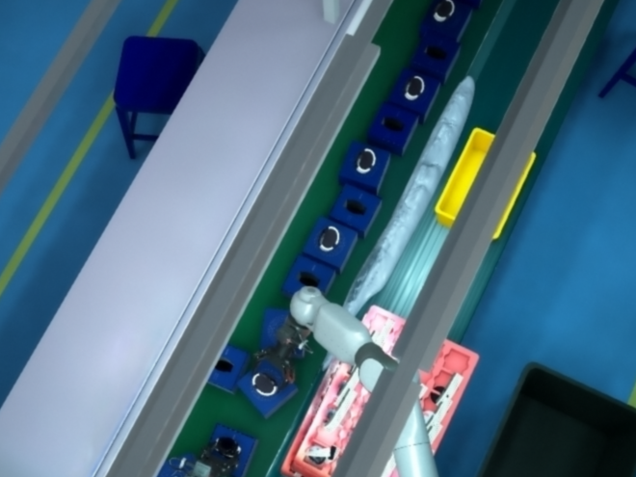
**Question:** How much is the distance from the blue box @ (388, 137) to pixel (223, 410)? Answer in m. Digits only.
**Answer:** 1.0

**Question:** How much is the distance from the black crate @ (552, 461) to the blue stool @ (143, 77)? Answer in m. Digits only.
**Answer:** 2.1

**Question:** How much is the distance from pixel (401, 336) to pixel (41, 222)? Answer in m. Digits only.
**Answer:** 2.6

